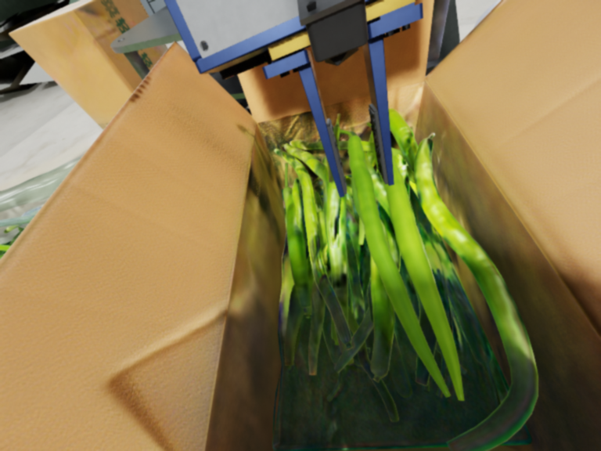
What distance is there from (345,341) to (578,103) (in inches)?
7.21

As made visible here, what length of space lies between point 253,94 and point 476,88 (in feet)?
0.65

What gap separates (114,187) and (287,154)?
0.572 ft

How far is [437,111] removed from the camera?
0.23 m

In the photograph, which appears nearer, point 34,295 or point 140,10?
point 34,295

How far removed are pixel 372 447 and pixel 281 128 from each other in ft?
0.98

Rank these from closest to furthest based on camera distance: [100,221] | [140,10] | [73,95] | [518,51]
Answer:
1. [100,221]
2. [518,51]
3. [140,10]
4. [73,95]

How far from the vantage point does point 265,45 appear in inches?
5.04

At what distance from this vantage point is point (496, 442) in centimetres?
11.0

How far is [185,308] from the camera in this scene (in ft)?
0.43

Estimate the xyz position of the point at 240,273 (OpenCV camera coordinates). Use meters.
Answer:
(-0.043, 0.035, 0.177)

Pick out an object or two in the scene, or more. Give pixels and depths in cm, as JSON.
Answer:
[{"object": "green pepper", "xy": [483, 269], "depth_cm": 15.1}]

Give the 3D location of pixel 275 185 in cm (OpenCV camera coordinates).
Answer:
(-3.3, -5.1, 31.4)

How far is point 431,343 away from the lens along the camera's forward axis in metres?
0.14

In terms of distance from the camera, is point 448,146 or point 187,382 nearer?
point 187,382

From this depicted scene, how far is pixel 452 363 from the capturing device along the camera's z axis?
0.12 m

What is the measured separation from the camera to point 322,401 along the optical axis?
0.650 ft

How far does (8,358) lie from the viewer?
0.260 ft
